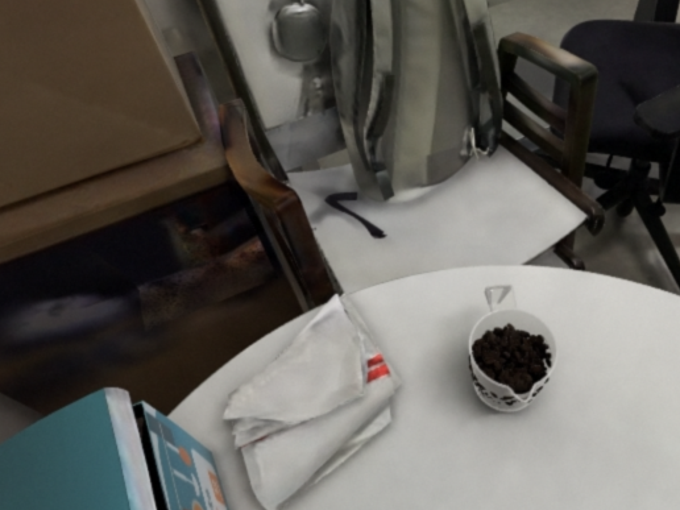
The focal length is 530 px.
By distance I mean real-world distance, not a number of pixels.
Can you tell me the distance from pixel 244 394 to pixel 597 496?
0.354m

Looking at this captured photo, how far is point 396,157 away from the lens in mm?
916

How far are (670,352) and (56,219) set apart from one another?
2.636ft

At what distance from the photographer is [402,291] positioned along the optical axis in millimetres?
633

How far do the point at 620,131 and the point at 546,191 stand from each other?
332 mm

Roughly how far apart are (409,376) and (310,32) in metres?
0.588

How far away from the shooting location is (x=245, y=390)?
1.810 feet

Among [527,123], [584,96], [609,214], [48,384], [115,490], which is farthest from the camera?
[609,214]

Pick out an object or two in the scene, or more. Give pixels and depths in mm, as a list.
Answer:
- clear container [504, 298]: 506 mm
- folded towel [273, 475]: 509 mm
- white cloth [265, 407]: 533 mm

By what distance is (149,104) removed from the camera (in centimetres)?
75.1

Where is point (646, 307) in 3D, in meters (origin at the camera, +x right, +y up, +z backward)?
(0.348, -0.060, -0.562)

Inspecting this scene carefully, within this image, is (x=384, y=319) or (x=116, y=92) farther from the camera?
(x=116, y=92)

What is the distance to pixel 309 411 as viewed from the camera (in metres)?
0.520

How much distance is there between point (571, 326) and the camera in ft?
1.859

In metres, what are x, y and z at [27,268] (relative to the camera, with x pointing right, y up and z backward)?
(-0.445, -0.018, -0.816)

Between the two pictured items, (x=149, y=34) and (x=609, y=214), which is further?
(x=609, y=214)

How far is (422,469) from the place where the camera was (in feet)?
1.680

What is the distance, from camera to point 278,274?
3.379 ft
